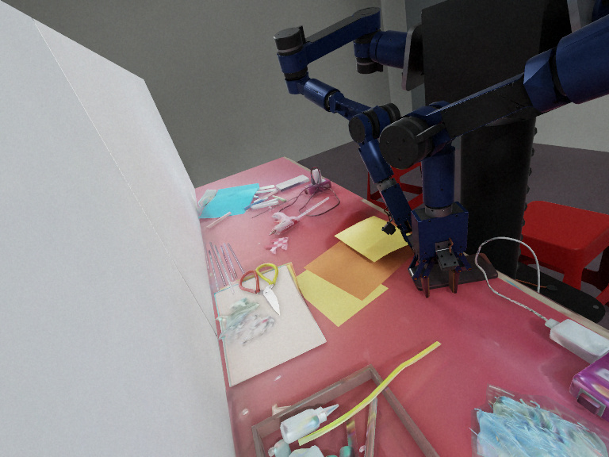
estimated depth of the off-white cardboard sheet near (242,362) = 56.9 centimetres
sensor-to-turquoise sheet near (238,201) distance = 135.0 centimetres
the point at (588,220) camera distance = 107.9 centimetres
the yellow paper sheet near (328,305) distance from viewpoint = 64.9 centimetres
direct distance the yellow paper sheet near (328,305)–the turquoise sheet near (238,201) = 84.3 centimetres
depth reading for the point at (277,198) = 124.6 centimetres
